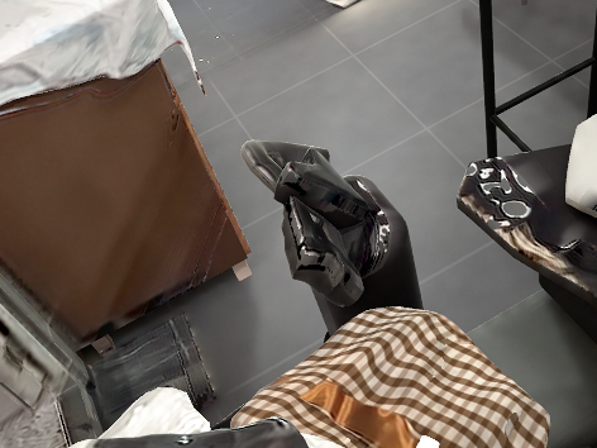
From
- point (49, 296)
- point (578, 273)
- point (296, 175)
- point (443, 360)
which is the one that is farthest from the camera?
point (49, 296)

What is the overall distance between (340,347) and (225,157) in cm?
131.4

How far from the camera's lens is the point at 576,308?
1010mm

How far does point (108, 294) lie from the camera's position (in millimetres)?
1758

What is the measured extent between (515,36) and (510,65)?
0.139m

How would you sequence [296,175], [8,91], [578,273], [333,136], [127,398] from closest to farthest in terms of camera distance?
[578,273] < [296,175] < [8,91] < [127,398] < [333,136]

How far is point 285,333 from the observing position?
1866 mm

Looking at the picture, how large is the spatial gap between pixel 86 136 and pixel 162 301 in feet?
1.821

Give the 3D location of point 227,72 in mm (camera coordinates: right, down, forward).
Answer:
(-251, -530, 2581)

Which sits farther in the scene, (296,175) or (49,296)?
(49,296)

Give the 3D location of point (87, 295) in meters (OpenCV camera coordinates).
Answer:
(-0.494, 0.168, 1.732)

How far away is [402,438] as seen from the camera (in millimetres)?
917

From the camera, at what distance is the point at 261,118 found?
239.1cm

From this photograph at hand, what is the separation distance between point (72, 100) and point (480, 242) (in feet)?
3.499

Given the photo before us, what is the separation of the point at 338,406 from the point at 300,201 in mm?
328

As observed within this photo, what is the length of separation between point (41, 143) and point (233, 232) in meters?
0.546

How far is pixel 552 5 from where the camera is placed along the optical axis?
2404mm

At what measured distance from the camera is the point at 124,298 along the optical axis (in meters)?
1.790

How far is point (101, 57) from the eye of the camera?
133.8 centimetres

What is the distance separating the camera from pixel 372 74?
2400 millimetres

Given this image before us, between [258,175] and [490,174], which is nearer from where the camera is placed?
[490,174]

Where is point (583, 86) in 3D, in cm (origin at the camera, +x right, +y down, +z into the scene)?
(83.2, -40.0, 215.1)

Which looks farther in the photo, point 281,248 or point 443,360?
point 281,248
